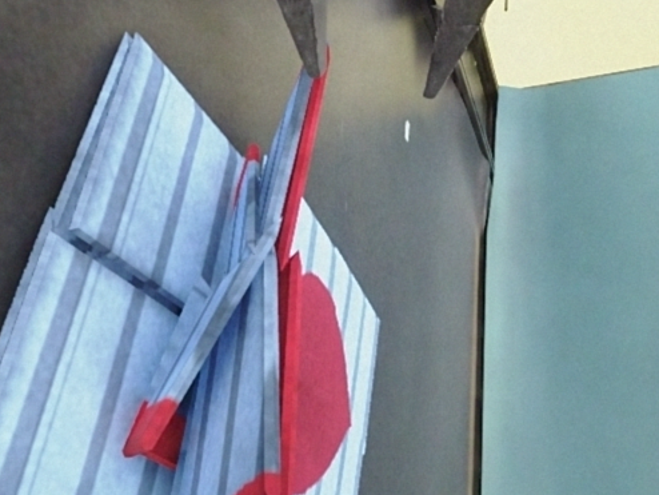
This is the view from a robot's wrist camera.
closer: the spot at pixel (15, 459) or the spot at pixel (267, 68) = The spot at pixel (15, 459).
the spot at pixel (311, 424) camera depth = 11.2 inches.
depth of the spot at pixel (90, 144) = 8.0 inches.
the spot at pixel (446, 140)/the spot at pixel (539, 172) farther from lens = The spot at pixel (539, 172).
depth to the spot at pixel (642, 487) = 24.4 inches.
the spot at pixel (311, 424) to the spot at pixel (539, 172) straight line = 25.4 inches.
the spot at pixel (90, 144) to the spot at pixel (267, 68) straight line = 5.5 inches.
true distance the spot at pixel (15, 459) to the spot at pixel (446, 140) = 22.7 inches.
